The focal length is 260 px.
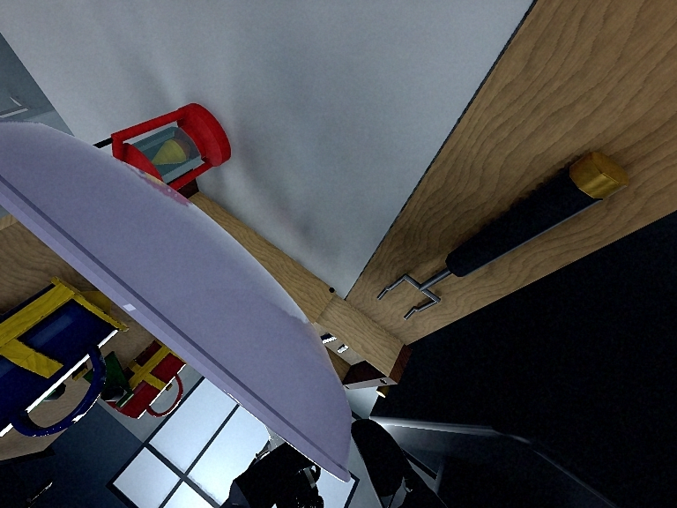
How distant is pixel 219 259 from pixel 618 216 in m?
0.173

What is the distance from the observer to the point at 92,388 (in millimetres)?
206

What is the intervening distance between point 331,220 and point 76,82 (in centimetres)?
39.6

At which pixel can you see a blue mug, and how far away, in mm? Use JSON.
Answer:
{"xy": [65, 340], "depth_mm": 204}

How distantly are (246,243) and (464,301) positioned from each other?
258mm

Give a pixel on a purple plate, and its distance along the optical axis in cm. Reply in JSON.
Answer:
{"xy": [224, 286], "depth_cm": 5.6}

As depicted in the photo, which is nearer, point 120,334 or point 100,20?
point 100,20

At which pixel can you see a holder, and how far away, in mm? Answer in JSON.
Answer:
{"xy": [55, 297], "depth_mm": 201}

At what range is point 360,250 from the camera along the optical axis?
0.250 meters

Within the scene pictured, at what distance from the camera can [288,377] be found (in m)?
0.059

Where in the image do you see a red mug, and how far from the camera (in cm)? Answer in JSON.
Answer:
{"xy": [145, 399], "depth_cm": 40.9}

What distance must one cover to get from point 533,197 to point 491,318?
26.3 cm

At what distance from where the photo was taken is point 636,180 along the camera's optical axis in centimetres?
11.0

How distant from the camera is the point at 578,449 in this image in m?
0.213

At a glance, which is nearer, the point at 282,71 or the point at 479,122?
the point at 479,122

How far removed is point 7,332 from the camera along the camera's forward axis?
0.604ft

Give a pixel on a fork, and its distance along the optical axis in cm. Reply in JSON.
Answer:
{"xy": [572, 190], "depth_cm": 11.0}

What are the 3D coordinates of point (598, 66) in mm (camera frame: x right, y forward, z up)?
(96, 95, 69)

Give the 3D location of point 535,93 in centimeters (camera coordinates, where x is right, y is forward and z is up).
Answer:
(8.3, 10.9, 6.8)

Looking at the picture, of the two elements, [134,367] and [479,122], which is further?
[134,367]

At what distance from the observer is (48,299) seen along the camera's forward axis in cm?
19.9

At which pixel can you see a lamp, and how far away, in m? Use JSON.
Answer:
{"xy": [163, 146], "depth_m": 0.212}

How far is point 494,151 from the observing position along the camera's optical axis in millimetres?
132
